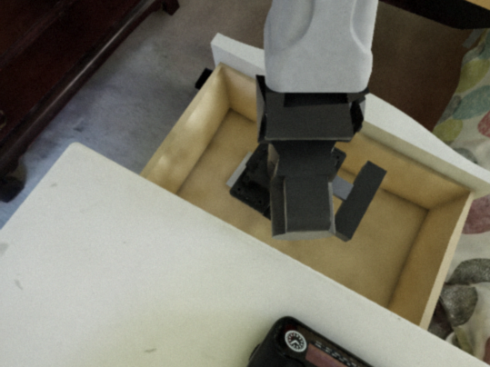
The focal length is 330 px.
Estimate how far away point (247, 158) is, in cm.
52.7
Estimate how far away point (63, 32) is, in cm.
87.9
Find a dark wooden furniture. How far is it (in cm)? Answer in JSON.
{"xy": [30, 64], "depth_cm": 84.1}
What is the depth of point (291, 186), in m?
0.264
